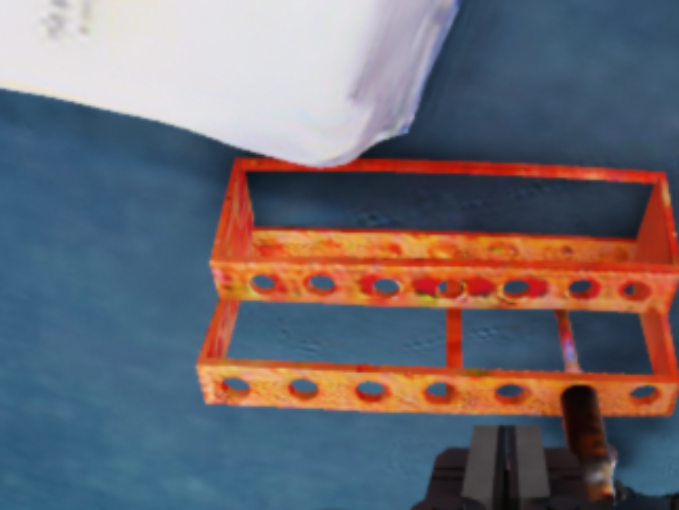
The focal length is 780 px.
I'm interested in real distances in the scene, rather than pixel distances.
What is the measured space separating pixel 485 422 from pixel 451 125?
0.190m

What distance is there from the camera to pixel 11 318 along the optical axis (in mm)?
406

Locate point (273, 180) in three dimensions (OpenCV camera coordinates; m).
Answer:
(-0.029, -0.032, 0.334)

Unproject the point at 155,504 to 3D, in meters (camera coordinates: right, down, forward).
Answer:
(-0.132, 0.167, 0.511)

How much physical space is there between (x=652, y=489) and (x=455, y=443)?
0.141 meters

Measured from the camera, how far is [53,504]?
528 mm

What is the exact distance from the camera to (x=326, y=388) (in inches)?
11.10

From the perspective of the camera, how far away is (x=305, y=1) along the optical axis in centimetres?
22.4

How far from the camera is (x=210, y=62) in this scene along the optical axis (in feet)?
0.779

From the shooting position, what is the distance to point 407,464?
0.455 meters

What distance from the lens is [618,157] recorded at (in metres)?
0.307

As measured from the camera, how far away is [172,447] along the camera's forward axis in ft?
1.527

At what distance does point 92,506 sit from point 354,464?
0.207 metres

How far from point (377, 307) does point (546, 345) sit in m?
0.089
